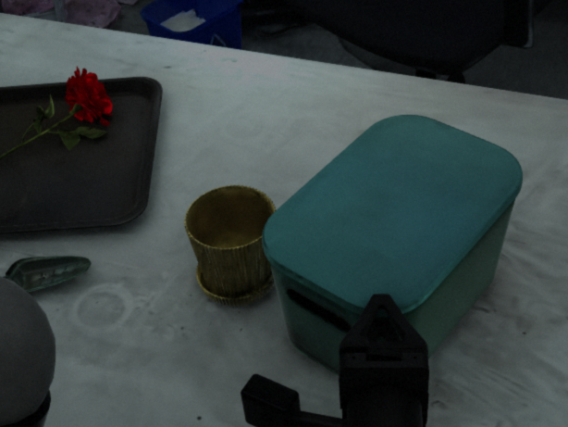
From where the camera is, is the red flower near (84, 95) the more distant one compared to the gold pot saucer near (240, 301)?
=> Yes.
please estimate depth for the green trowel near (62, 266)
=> 99.3cm.
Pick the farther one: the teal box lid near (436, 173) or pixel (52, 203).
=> Pixel (52, 203).
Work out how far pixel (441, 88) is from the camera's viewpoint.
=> 120.0cm.
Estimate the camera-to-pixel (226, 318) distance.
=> 93.5cm.
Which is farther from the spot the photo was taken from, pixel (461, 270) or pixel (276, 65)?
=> Pixel (276, 65).
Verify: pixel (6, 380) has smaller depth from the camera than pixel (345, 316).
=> Yes.
